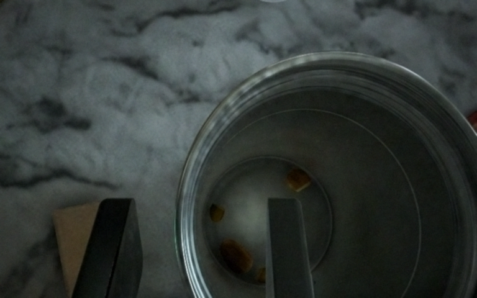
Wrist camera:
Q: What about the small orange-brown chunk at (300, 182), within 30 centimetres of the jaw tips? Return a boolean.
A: true
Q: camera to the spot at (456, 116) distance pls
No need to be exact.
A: 16 centimetres
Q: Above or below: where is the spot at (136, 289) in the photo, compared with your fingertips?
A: below
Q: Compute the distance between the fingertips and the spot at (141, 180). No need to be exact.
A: 15 centimetres
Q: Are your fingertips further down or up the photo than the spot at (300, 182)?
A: down
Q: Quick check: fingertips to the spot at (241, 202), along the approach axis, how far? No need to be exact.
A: 11 centimetres
